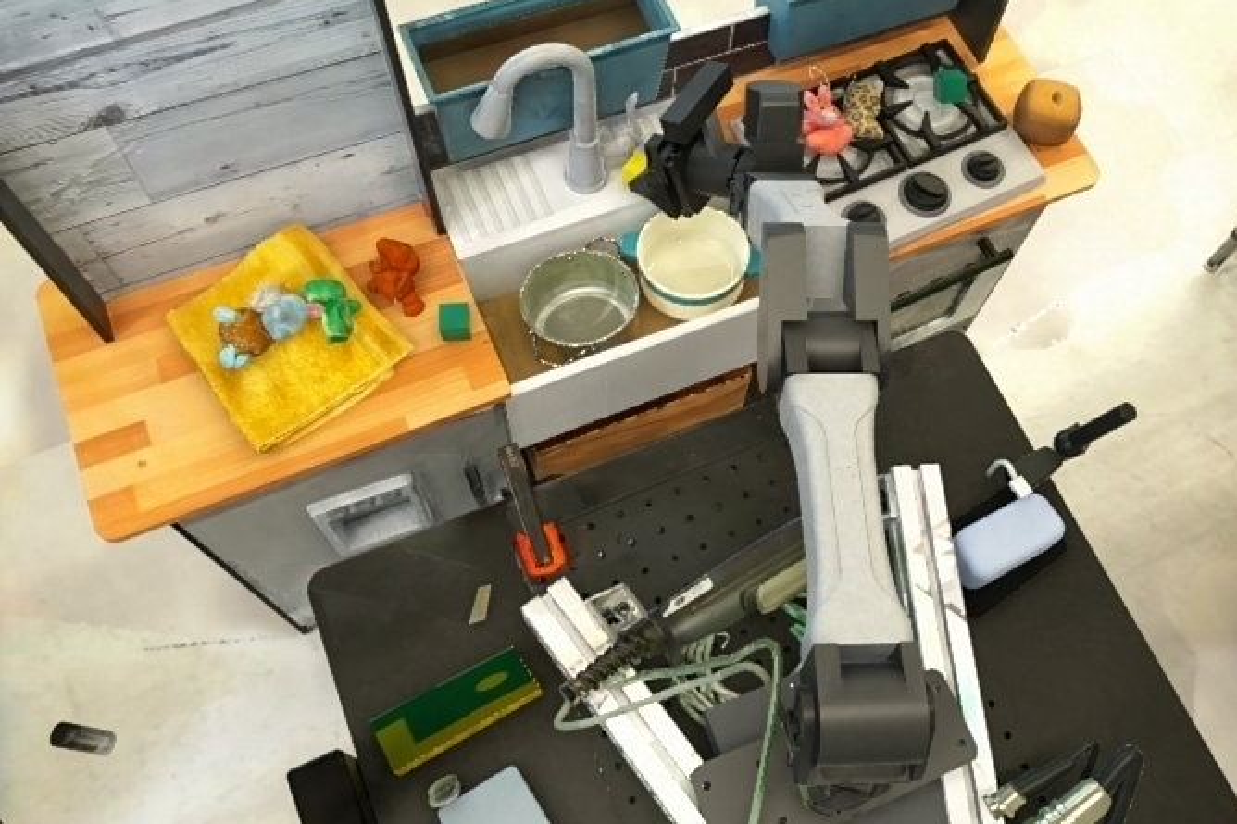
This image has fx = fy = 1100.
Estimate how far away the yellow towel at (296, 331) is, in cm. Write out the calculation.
True size ≈ 17.2 cm
Opposite edges: (213, 394), (357, 286)
Size in the image = sqrt((357 - 213)^2 + (394 - 286)^2) = 180 px
Depth = focal length * true size / size in the image = 1100 * 17.2 / 180 = 105.1 cm
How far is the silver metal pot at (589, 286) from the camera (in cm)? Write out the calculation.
True size ≈ 12.9 cm
Opposite edges: (524, 321), (636, 281)
Size in the image = sqrt((636 - 524)^2 + (321 - 281)^2) = 119 px
Depth = focal length * true size / size in the image = 1100 * 12.9 / 119 = 119.2 cm
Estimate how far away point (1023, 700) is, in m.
0.869
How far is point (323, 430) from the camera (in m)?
1.069
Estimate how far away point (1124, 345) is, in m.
1.852
